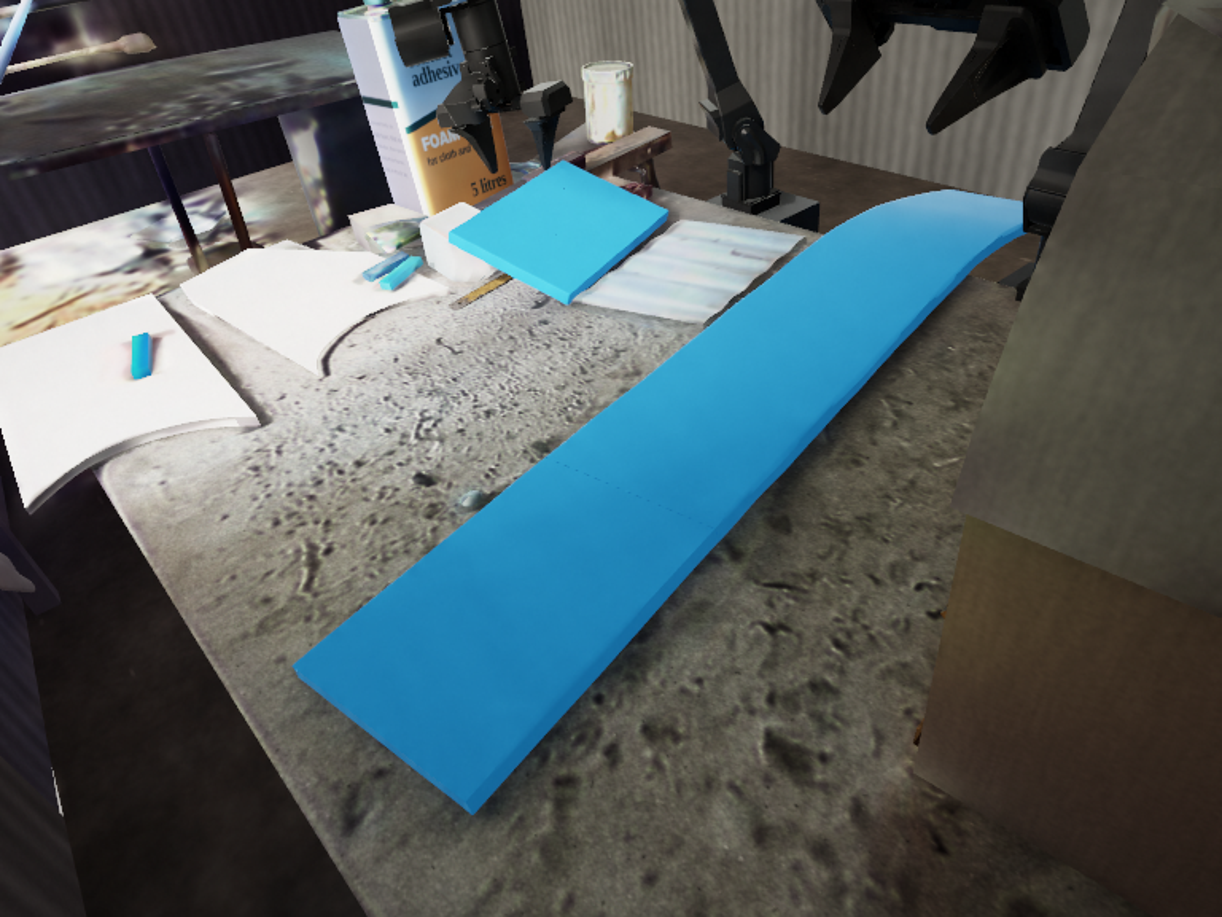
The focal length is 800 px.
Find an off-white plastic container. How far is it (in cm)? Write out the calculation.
Location: (610, 97)
Opposite edges: (585, 111), (632, 108)
Span in pixels = √((632 - 585)² + (111 - 108)²) = 47 px
Actual span ≈ 8.2 cm
Depth = focal length × actual span / span in pixels = 800 × 8.2 / 47 = 139.6 cm
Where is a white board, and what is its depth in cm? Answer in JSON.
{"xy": [91, 421], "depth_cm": 88.6}
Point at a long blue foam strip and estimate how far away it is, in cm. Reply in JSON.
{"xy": [791, 355], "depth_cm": 81.7}
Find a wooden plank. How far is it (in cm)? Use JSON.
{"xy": [629, 150], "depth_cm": 135.5}
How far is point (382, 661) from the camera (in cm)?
56.7
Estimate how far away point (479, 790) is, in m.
0.481
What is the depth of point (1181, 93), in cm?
27.8
